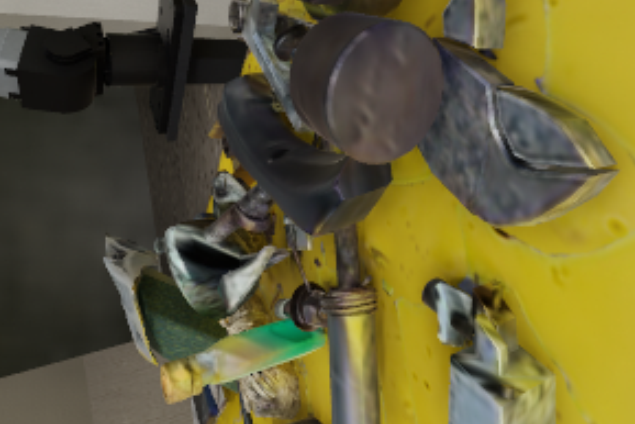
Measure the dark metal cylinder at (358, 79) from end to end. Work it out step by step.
Real span: about 5.8 cm
Endpoints: (297, 48), (434, 117)
Apparent span = sqrt((434 - 297)^2 + (117 - 48)^2) = 153 px
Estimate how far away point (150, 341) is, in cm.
41.1
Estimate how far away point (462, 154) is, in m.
0.17
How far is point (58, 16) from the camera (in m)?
0.79
